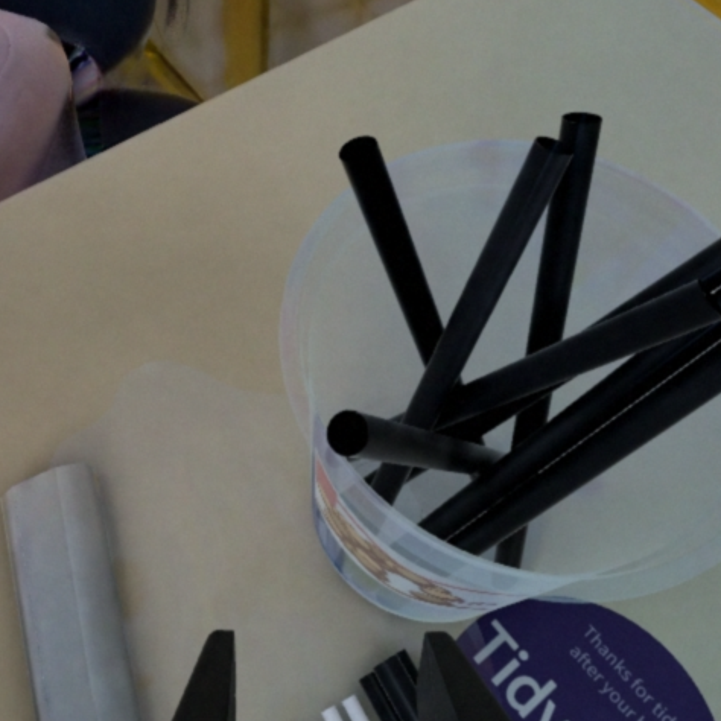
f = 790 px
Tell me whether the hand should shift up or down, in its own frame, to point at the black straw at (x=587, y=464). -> down
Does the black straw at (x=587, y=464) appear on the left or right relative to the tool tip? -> right
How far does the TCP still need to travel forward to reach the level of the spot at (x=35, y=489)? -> ~18.5cm
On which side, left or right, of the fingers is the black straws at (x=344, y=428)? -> right
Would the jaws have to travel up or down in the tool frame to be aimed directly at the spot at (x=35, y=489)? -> down
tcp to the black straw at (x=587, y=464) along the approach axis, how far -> ~12.0cm
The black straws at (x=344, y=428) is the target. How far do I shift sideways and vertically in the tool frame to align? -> right by 1.1cm, down by 2.9cm
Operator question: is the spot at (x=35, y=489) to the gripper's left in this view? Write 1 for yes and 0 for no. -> 1
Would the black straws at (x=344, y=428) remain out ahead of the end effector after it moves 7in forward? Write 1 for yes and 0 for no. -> 0
